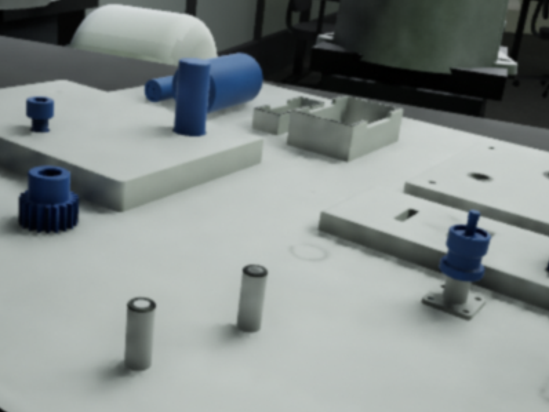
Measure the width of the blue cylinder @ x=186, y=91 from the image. 15mm
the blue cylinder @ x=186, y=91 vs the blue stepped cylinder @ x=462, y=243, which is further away The blue cylinder
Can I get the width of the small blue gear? 22mm
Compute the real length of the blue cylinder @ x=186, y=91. 38mm
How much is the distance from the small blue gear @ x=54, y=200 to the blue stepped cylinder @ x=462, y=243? 146mm
